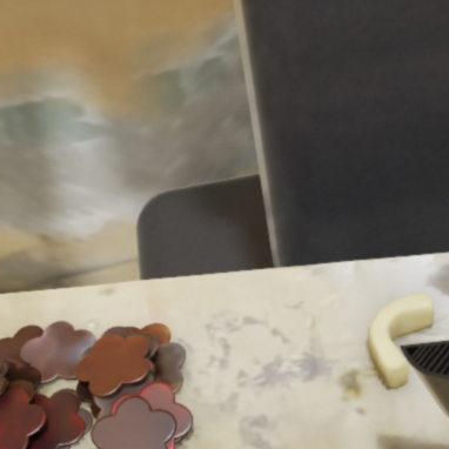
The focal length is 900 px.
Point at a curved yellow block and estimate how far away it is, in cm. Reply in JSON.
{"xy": [395, 369], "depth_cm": 43.1}
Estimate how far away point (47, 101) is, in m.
1.078
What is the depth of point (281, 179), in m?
0.604
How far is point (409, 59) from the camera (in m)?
0.537
